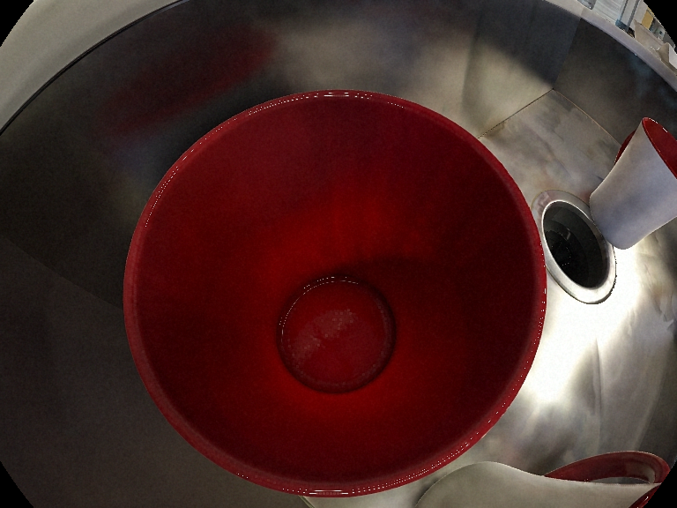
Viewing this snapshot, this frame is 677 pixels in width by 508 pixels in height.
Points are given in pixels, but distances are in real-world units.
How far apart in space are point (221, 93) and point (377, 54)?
0.203ft

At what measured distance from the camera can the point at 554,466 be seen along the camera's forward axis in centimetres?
10.0

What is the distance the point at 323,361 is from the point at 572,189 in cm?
29.0

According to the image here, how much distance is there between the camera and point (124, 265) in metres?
0.078

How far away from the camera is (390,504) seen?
0.334ft

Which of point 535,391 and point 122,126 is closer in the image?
point 122,126

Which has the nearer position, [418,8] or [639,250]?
[418,8]

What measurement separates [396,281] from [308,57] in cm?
9.9

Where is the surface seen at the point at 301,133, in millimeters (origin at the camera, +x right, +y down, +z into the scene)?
(-11, -35, 73)

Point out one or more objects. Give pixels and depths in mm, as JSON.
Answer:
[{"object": "red white mug", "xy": [633, 216], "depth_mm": 136}]

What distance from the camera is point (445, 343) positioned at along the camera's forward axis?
7.3cm

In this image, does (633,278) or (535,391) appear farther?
(633,278)

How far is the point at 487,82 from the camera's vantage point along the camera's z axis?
6.04 inches

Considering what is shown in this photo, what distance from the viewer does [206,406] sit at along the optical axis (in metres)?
0.042

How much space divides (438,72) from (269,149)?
10.6 cm

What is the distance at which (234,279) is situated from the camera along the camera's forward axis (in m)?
0.090

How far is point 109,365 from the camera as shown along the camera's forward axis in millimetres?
61

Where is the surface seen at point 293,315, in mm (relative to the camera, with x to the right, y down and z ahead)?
(-25, 34, 149)
